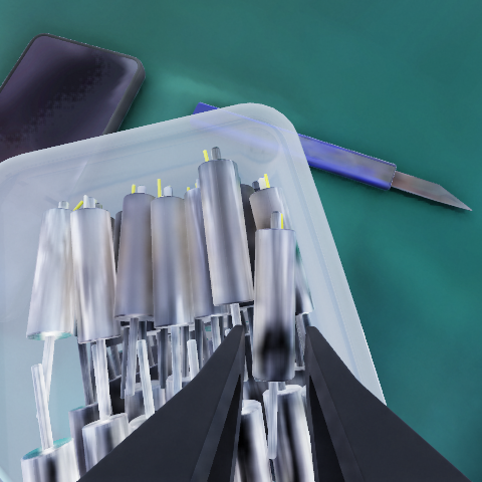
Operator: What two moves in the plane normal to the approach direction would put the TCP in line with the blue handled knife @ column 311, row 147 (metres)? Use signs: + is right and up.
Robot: (+0.021, +0.038)
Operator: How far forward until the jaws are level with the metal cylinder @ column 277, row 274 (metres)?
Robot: 0.010
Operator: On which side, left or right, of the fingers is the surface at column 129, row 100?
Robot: left
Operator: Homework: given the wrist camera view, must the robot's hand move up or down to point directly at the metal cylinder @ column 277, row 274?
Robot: up
